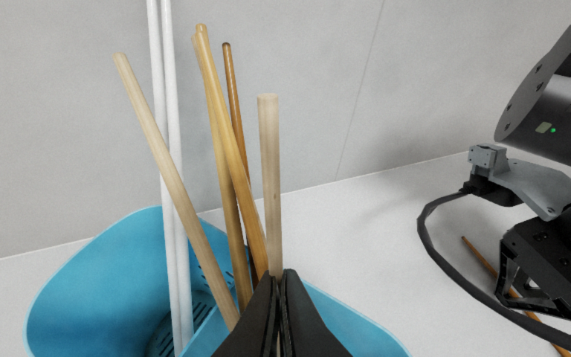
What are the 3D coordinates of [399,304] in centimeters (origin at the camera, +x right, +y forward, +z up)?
(10.8, 24.8, -11.9)

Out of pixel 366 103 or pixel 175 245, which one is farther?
pixel 366 103

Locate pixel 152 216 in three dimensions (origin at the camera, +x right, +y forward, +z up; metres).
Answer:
(-0.077, 0.153, -0.022)

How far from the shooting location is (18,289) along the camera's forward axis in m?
0.24

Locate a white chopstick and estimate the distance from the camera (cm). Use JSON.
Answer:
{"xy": [166, 9], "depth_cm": 12.0}

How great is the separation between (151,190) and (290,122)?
0.15m

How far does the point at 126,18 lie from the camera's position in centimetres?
15.6

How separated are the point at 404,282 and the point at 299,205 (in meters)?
0.14

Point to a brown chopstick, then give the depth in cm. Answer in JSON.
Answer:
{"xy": [486, 264], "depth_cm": 27.5}

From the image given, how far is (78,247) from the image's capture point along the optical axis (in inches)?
10.66

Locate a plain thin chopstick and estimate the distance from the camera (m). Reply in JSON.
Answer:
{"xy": [269, 100], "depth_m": 0.056}

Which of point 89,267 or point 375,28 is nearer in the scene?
point 89,267

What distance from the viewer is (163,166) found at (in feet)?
0.33

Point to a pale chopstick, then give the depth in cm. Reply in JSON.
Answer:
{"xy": [140, 109], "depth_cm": 9.4}

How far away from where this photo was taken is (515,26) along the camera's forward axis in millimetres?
255

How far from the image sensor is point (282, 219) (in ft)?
1.00

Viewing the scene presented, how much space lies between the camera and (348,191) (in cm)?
33.8

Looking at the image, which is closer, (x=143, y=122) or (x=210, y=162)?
(x=143, y=122)

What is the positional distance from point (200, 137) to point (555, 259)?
0.910 feet

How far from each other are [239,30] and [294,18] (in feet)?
0.13

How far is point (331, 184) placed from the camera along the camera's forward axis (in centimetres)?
34.5
